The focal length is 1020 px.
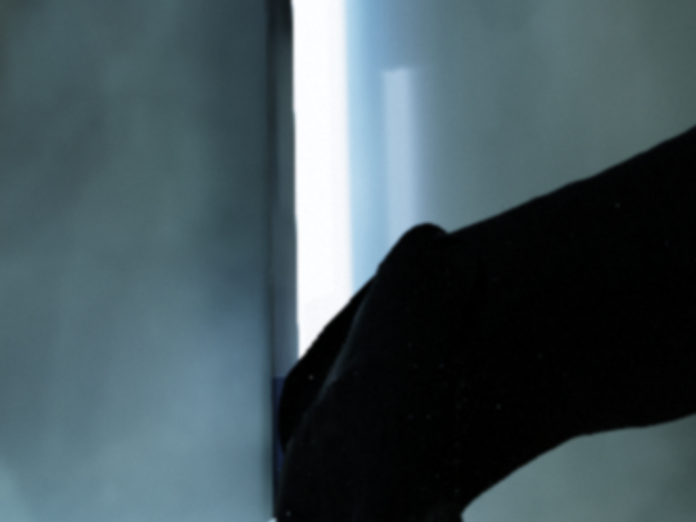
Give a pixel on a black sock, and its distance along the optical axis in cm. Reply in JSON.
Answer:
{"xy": [653, 292], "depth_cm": 16.7}

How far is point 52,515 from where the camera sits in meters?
0.579

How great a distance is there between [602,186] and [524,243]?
0.70 inches

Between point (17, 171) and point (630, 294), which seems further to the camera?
point (17, 171)

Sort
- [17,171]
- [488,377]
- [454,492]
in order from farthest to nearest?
[17,171], [488,377], [454,492]

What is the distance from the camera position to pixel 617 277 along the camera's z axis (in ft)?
0.527

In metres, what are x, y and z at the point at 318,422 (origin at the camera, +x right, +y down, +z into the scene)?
(-0.004, 0.021, 0.133)

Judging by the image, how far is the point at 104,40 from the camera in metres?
0.622

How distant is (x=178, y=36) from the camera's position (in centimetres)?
63.8

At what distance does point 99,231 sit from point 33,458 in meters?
0.135

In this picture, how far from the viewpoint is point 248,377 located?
0.625 m

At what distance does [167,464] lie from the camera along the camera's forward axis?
23.79 inches

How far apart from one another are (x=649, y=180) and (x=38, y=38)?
0.517 meters

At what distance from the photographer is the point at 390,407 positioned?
123 millimetres

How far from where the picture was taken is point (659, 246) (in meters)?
0.164

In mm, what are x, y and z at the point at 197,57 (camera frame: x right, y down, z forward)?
(-93, -125, 641)

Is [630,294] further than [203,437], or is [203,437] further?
[203,437]

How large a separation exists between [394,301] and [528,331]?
0.085ft
